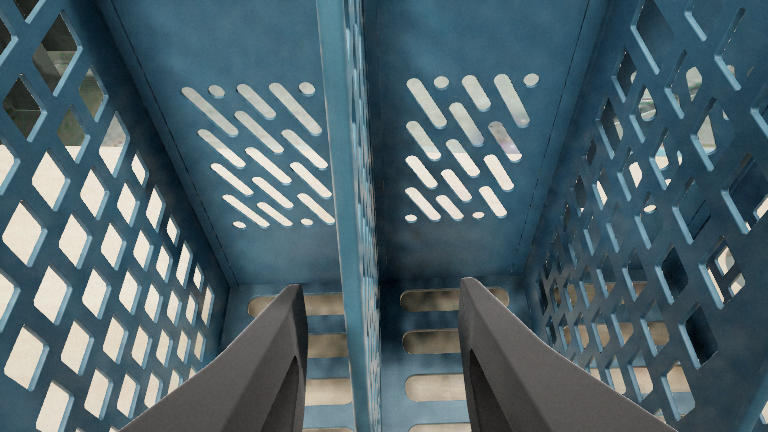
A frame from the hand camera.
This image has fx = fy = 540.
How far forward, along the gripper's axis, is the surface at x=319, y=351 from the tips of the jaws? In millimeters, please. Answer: 108 mm
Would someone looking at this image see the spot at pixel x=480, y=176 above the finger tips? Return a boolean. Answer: true
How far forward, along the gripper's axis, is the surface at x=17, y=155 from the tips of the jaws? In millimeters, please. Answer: 32 mm
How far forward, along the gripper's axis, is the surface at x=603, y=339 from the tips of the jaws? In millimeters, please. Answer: 109 mm
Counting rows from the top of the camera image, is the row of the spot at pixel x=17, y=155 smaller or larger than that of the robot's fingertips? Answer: smaller
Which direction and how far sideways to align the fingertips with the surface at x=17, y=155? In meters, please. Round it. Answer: left 0.09 m
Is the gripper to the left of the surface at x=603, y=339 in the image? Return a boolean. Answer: true
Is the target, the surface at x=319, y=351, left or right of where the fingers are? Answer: left
